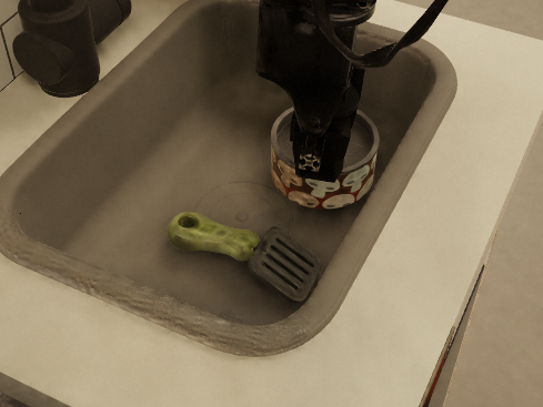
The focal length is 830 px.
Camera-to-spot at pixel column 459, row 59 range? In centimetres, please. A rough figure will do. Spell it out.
Forty-nine centimetres
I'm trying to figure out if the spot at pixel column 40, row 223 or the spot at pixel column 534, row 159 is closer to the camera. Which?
The spot at pixel column 40, row 223
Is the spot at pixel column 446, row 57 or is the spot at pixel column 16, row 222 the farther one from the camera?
The spot at pixel column 446, row 57
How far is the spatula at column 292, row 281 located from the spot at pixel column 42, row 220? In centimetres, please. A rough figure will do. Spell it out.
Fourteen centimetres
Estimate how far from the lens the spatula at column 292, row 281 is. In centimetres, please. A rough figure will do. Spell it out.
Forty-five centimetres
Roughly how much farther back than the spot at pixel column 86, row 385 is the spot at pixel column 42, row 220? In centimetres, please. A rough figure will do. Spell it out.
Nine centimetres
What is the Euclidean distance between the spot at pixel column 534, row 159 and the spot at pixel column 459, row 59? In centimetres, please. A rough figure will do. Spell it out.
Ninety-eight centimetres
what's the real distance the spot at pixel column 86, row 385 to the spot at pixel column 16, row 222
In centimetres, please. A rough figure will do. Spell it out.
Ten centimetres
